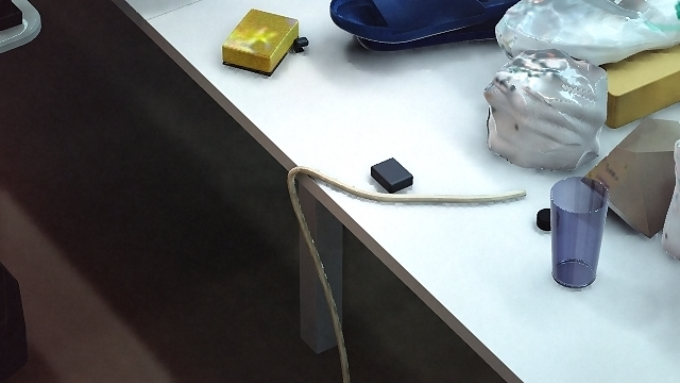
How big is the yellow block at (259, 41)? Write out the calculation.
Actual size ≈ 8.8 cm
Opposite edges: (230, 34), (290, 49)
Size in pixels = √((290 - 230)² + (49 - 34)²) = 62 px
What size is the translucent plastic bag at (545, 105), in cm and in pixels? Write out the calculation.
Actual size ≈ 15.7 cm
Opposite edges: (545, 48), (545, 169)
Size in pixels = 169 - 48 = 121 px
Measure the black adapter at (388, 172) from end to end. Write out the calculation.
Actual size ≈ 5.0 cm
Opposite edges: (378, 162), (404, 188)
Size in pixels = √((404 - 378)² + (188 - 162)²) = 37 px
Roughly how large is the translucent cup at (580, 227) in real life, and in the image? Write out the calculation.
Actual size ≈ 14.0 cm
Opposite edges: (580, 176), (580, 288)
Size in pixels = 288 - 176 = 112 px
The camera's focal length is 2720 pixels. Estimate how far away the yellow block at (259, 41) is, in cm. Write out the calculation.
Depth = focal length · actual size / size in pixels = 2720 · 8.8 / 62 = 386.1 cm
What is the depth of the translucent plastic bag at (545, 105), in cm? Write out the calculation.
Depth = focal length · actual size / size in pixels = 2720 · 15.7 / 121 = 352.9 cm
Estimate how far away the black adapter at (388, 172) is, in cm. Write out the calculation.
Depth = focal length · actual size / size in pixels = 2720 · 5.0 / 37 = 367.6 cm
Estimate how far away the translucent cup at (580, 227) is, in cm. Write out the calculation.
Depth = focal length · actual size / size in pixels = 2720 · 14.0 / 112 = 340.0 cm
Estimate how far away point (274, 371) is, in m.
4.33
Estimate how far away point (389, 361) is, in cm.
435.5
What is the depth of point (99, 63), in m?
4.98
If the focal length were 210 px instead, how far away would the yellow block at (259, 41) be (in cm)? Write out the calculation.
Depth = focal length · actual size / size in pixels = 210 · 8.8 / 62 = 29.8 cm
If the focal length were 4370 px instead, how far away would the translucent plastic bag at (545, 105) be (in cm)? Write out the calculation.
Depth = focal length · actual size / size in pixels = 4370 · 15.7 / 121 = 567.0 cm
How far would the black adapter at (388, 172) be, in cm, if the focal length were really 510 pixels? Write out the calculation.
Depth = focal length · actual size / size in pixels = 510 · 5.0 / 37 = 68.9 cm
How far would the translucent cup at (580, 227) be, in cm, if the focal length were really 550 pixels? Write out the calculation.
Depth = focal length · actual size / size in pixels = 550 · 14.0 / 112 = 68.8 cm
